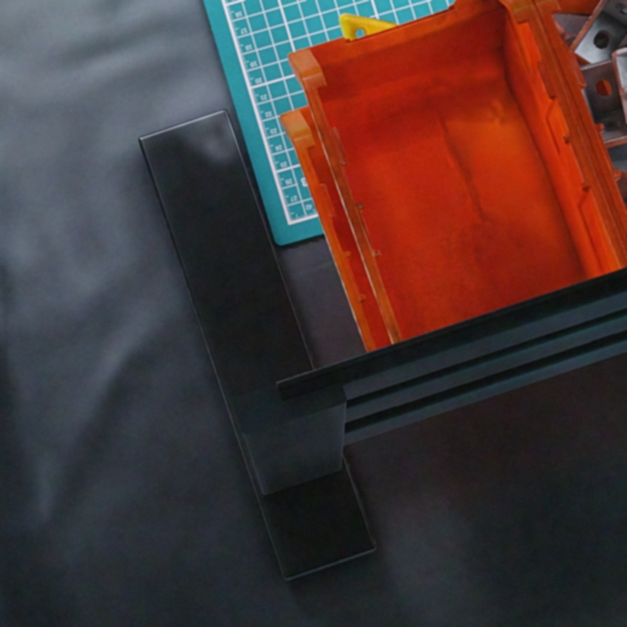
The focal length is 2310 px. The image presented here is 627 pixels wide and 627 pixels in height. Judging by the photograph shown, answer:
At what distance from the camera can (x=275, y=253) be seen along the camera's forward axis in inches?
49.07

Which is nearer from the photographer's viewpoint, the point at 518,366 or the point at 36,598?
the point at 518,366

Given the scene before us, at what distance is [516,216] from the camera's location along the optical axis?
3.421ft

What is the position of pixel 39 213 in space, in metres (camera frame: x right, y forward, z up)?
(-0.151, 1.277, 0.055)

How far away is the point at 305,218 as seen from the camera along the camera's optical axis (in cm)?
127.2

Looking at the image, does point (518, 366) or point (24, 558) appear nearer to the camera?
point (518, 366)

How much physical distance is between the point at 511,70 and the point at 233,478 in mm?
316

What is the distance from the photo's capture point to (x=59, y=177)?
1.280 m

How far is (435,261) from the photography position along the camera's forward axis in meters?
1.039

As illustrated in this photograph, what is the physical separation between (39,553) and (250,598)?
0.117 meters

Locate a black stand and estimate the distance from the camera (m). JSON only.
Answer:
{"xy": [269, 403], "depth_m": 0.865}

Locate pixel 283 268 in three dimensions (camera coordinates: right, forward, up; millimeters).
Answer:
(-16, 1270, 25)

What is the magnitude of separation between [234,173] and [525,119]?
0.247m

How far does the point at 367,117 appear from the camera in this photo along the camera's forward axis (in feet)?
3.450

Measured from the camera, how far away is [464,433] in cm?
125.4

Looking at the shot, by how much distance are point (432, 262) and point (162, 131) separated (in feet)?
0.881

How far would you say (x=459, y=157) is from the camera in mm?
1049
